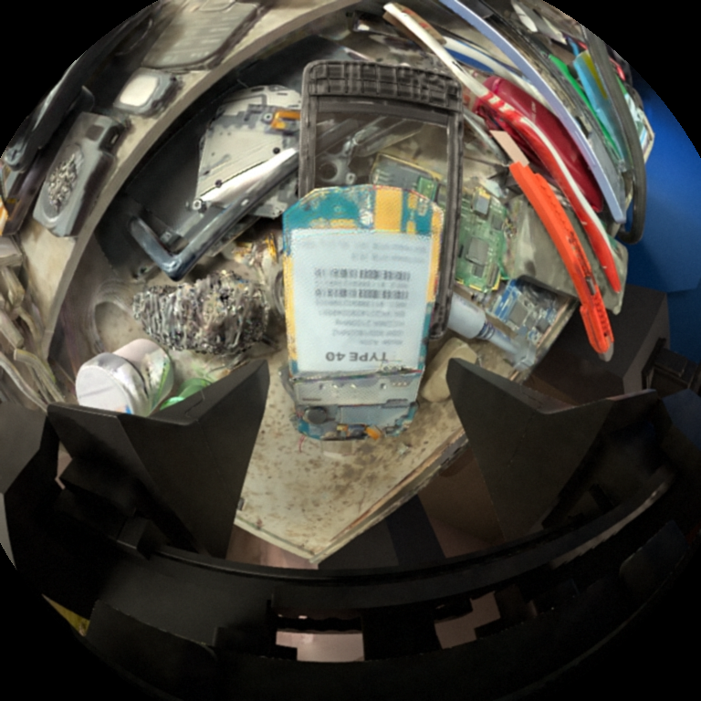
Query: Determine the physical width of the phone component at pixel (341, 284).
a) 110 mm b) 60 mm
Result: b
Query: Please estimate how far the phone component at pixel (341, 284) lies from the red utility knife at pixel (593, 305).
a) 95 mm b) 135 mm
Result: b
